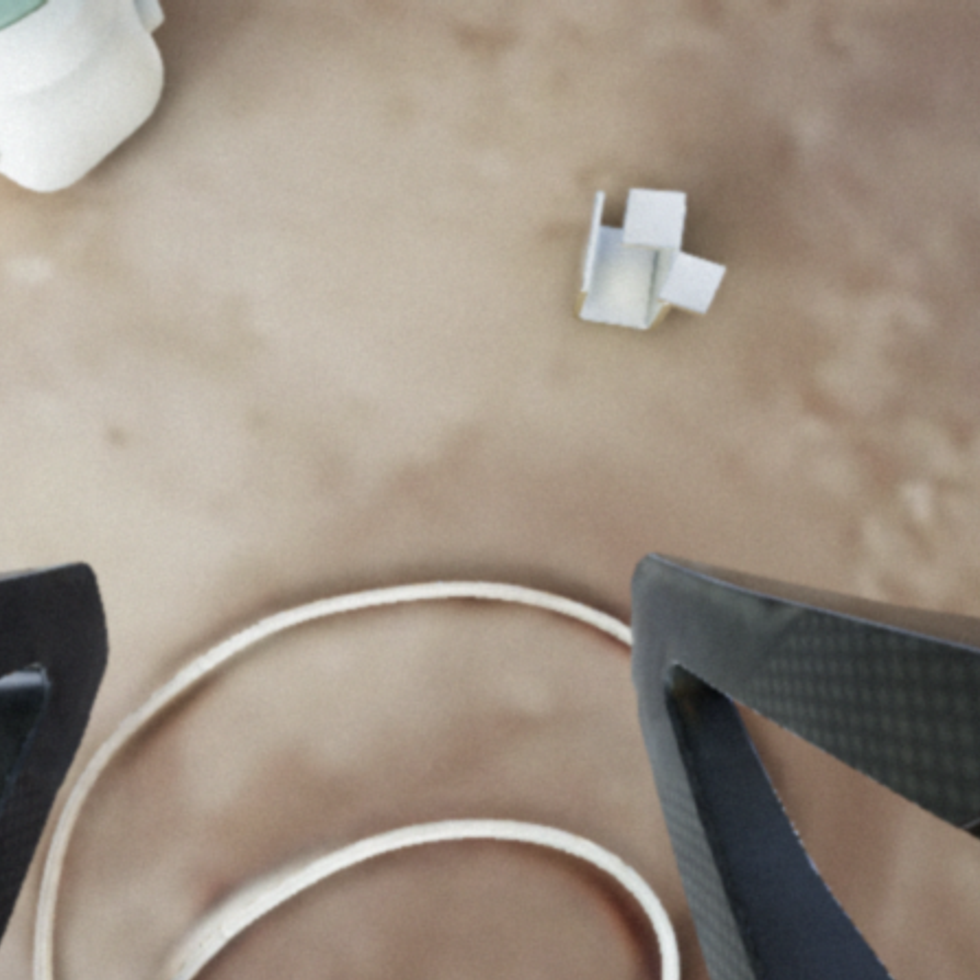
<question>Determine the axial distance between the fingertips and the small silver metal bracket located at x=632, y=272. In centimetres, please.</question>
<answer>15.2 cm.</answer>
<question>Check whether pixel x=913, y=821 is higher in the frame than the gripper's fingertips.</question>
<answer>No.</answer>
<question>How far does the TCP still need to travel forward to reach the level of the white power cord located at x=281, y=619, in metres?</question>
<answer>0.090 m.</answer>
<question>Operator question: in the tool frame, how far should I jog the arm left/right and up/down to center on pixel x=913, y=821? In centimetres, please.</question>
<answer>Right 13.9 cm and down 10.5 cm.</answer>
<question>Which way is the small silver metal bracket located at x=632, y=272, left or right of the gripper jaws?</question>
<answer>Right.</answer>
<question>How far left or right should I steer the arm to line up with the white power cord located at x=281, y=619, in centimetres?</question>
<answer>Left 3.1 cm.</answer>
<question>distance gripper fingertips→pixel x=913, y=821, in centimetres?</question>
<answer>18.6 cm.</answer>
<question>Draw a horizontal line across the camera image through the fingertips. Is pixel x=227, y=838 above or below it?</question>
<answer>Below.</answer>
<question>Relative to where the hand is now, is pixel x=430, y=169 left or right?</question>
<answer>Right.</answer>
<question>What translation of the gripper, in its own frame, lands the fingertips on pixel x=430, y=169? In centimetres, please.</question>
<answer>Right 1.1 cm, up 5.5 cm and forward 17.9 cm.</answer>
